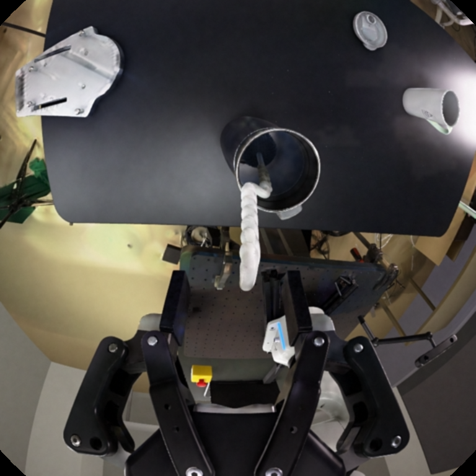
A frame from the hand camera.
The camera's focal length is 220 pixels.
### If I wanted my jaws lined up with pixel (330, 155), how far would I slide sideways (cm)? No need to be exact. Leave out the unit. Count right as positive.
20

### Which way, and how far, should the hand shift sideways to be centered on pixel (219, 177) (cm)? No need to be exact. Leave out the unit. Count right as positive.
-4

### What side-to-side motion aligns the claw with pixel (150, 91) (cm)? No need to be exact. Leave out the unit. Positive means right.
-16

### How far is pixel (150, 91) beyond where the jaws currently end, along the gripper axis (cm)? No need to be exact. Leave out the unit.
33

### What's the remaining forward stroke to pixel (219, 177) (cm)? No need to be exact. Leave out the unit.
32

